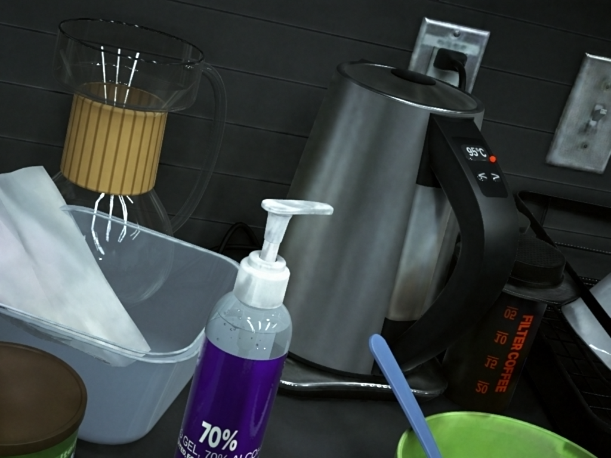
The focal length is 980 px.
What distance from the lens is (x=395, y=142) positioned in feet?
2.297

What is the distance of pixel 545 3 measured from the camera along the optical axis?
886mm

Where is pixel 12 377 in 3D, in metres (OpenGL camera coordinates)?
(-0.164, -0.083, -0.547)

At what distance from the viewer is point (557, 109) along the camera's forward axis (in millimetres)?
933

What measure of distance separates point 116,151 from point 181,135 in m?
0.130

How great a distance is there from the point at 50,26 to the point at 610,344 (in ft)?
1.708

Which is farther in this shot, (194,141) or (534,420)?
(194,141)

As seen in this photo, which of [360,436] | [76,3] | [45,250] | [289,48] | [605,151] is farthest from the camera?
[605,151]

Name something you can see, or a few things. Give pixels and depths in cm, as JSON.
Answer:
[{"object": "glass coffee maker", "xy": [141, 70], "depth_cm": 70.4}, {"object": "purple pump bottle", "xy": [253, 310], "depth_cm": 51.4}]

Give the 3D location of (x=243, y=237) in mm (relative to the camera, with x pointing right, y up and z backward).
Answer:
(-59, -8, -922)

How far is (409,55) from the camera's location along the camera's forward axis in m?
0.880

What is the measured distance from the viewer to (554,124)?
0.938 m

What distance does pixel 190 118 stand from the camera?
864 millimetres

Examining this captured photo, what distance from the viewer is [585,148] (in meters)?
0.950

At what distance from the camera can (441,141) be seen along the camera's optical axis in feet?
2.252

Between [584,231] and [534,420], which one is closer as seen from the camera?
[534,420]

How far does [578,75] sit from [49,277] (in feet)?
1.744

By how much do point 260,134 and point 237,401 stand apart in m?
0.403
